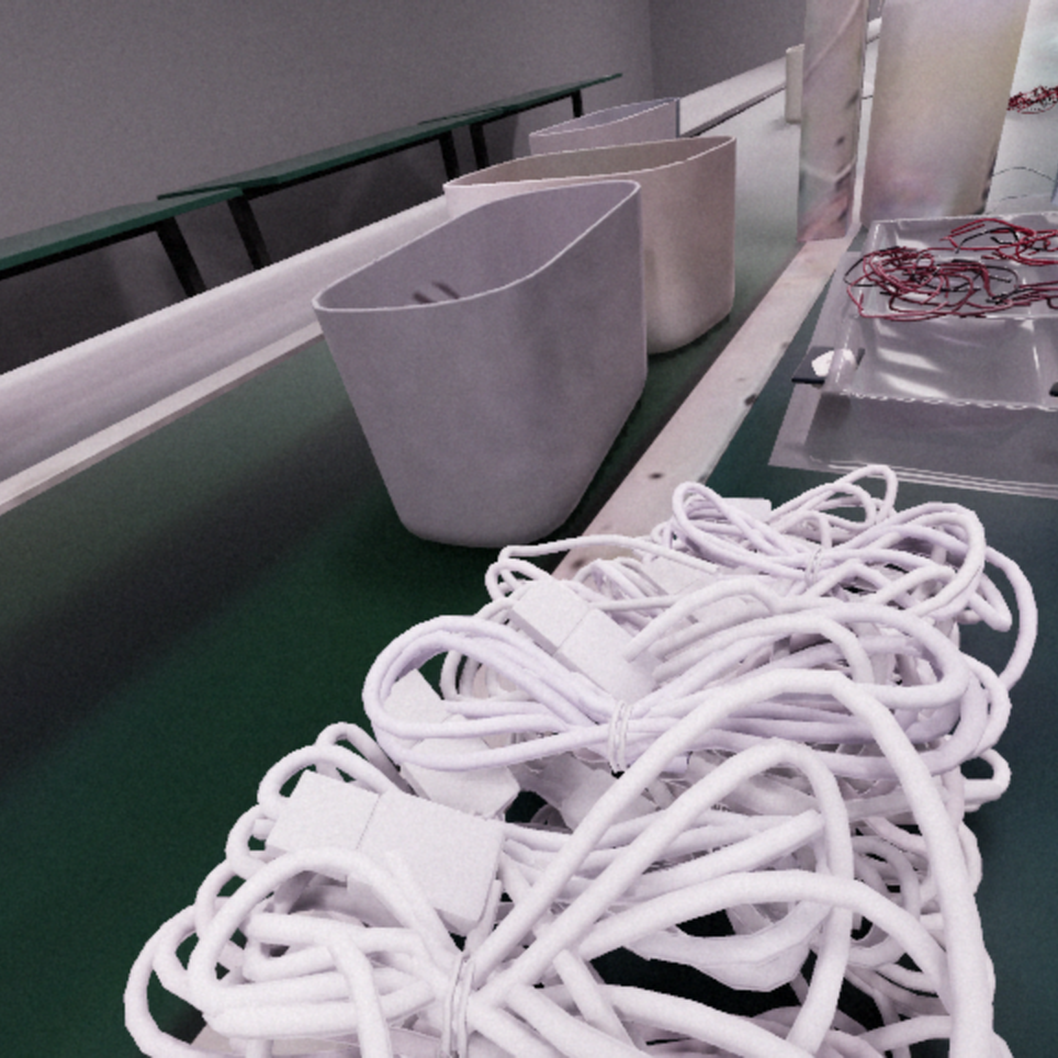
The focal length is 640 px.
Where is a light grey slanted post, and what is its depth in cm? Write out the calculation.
Location: (840, 56)
Opposite edges: (800, 119), (859, 122)
Size in the image = √((859 - 800)² + (122 - 119)²) = 59 px
Real size ≈ 4.7 cm
Distance from the camera = focal length · real size / size in the image = 640 · 4.7 / 59 = 51.0 cm
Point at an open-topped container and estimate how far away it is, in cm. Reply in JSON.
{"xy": [550, 335], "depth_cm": 24.9}
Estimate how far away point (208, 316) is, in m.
0.777
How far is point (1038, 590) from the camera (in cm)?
21.9
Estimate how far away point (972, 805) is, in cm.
15.7
